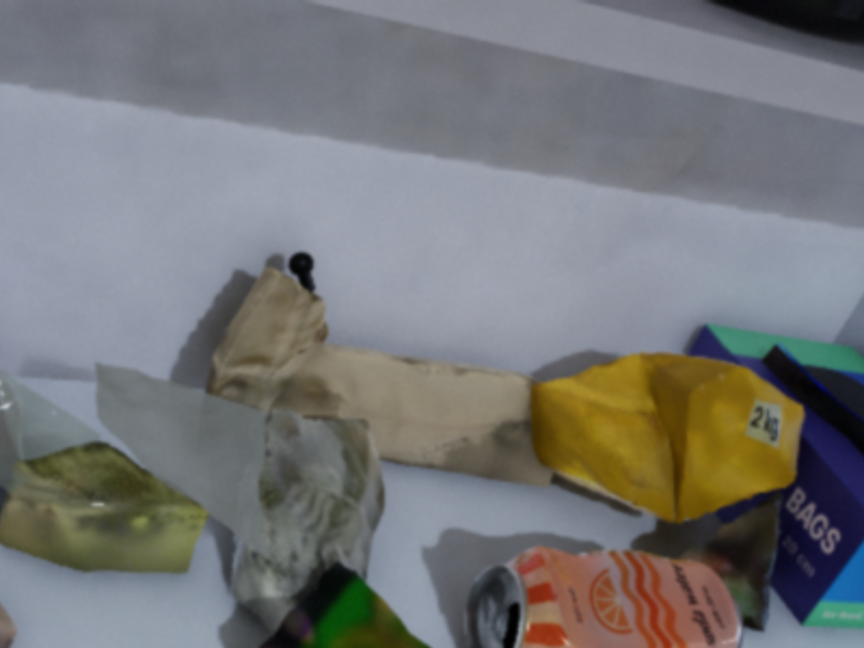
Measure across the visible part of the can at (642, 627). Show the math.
Real size ~ 13.0 cm
Edges: (464, 620), (742, 632)
Size in pixels = sqrt((742 - 464)**2 + (632 - 620)**2) = 278 px
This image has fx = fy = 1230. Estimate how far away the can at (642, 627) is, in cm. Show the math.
Depth = focal length * real size / size in pixels = 1230 * 13.0 / 278 = 57.5 cm
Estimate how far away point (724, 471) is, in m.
0.689
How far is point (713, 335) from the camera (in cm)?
79.1
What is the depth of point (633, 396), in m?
0.701
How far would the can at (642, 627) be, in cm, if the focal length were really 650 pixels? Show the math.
Depth = focal length * real size / size in pixels = 650 * 13.0 / 278 = 30.4 cm
